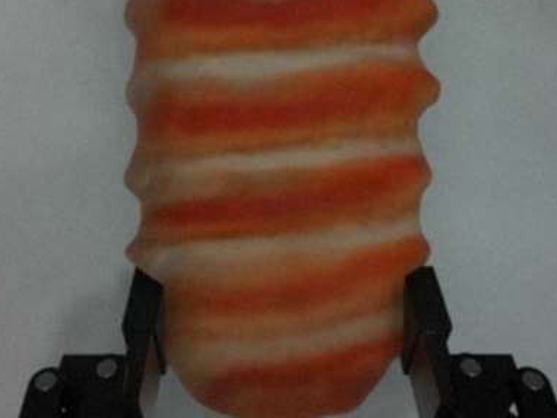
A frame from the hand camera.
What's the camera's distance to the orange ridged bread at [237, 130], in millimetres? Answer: 104 millimetres
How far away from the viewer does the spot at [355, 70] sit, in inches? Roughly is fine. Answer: 4 inches
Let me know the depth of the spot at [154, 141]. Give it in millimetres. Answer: 109 millimetres
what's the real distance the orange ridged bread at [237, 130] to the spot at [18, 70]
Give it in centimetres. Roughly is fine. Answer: 9 centimetres
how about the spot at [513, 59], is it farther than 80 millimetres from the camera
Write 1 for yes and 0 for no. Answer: 1
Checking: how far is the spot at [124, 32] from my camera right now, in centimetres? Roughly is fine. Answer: 15 centimetres
